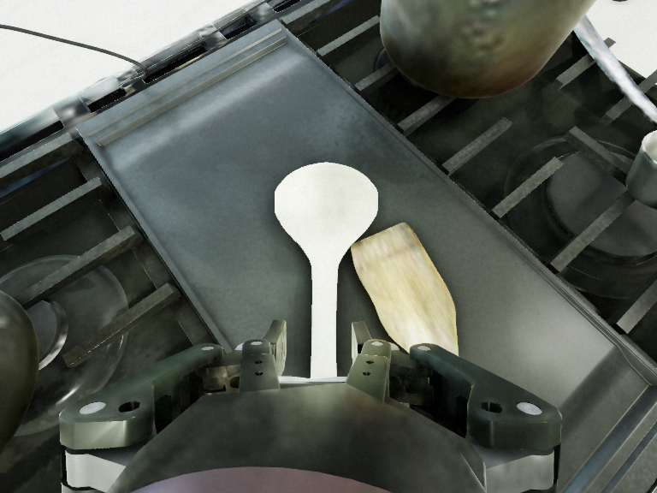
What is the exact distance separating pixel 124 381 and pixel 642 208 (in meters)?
0.423

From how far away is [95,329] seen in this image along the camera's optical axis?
11.09 inches

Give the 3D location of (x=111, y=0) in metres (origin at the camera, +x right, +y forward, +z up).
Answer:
(-0.276, 0.422, 0.313)

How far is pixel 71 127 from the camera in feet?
1.032

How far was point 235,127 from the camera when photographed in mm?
313

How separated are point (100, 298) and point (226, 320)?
131mm

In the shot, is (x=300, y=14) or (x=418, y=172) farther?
(x=300, y=14)

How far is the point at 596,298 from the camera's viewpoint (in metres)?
0.303

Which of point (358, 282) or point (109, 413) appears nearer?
point (109, 413)

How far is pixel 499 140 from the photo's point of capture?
0.364 metres

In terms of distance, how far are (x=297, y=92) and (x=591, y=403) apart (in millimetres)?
353

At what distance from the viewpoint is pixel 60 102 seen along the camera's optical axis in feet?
1.068

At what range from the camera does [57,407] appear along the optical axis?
0.865 feet

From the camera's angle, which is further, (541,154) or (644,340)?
(541,154)

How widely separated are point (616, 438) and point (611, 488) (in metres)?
0.031

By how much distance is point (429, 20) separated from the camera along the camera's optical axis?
25.8 cm

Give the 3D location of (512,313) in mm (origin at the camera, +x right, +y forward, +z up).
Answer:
(140, 251, -51)
